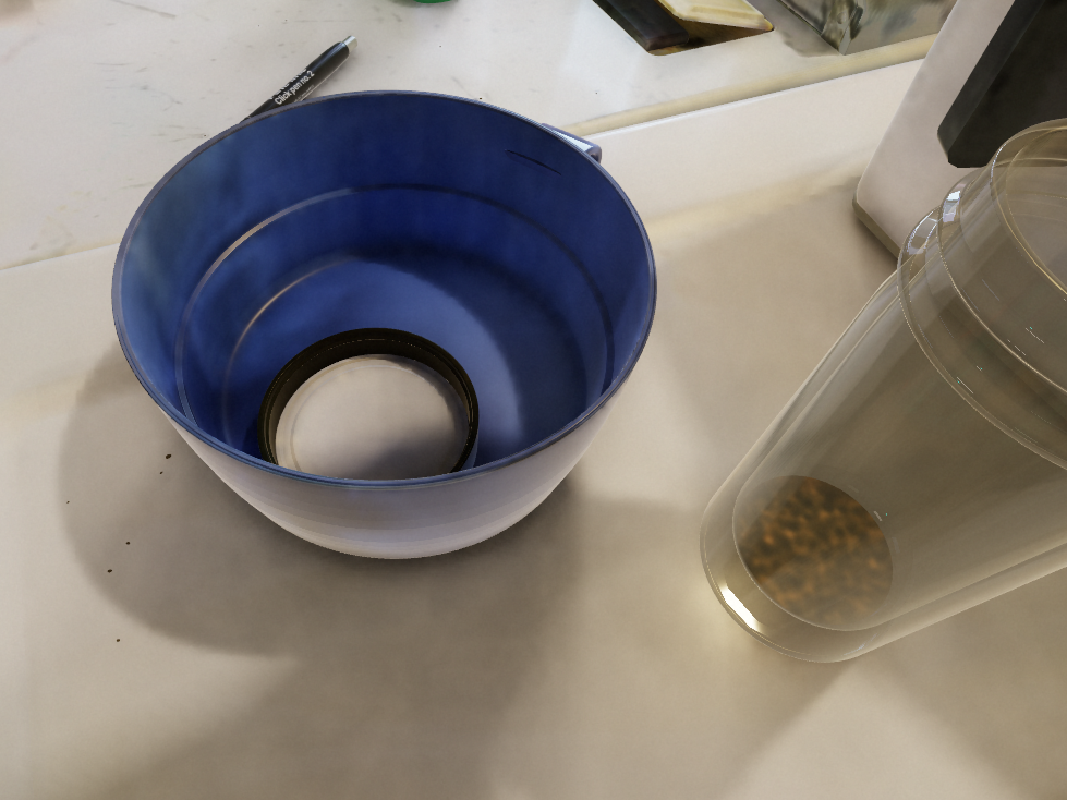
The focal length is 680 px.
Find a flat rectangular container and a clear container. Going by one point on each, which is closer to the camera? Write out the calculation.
Flat rectangular container: pixel (712, 0), depth ≈ 42.3 cm
Clear container: pixel (992, 448), depth ≈ 8.0 cm
Compare the depths: 8.0 < 42.3
Answer: clear container
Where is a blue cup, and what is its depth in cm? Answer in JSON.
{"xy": [540, 316], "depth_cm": 19.0}
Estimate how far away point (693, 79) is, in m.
0.40
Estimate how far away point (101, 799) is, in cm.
12.5
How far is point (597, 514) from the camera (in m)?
0.16
